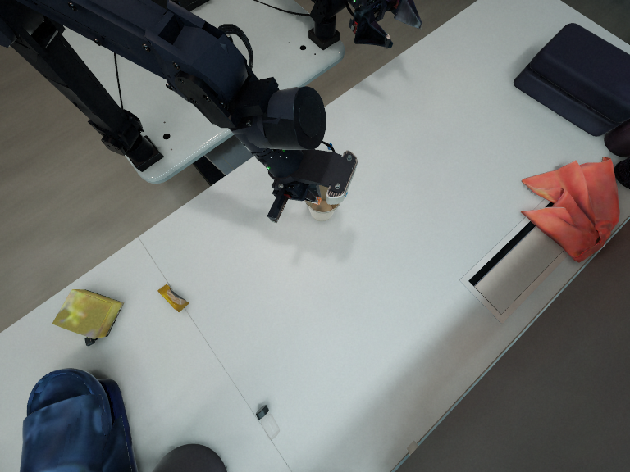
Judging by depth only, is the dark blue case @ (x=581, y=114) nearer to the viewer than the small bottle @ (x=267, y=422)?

nope

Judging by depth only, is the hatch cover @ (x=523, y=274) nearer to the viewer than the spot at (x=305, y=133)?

nope

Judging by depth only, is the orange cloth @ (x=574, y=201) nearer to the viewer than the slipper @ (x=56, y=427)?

nope

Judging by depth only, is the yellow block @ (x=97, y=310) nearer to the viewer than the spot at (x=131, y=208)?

yep

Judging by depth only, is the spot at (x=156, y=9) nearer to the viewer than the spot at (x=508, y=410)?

yep

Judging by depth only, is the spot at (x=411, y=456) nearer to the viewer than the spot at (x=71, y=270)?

yep

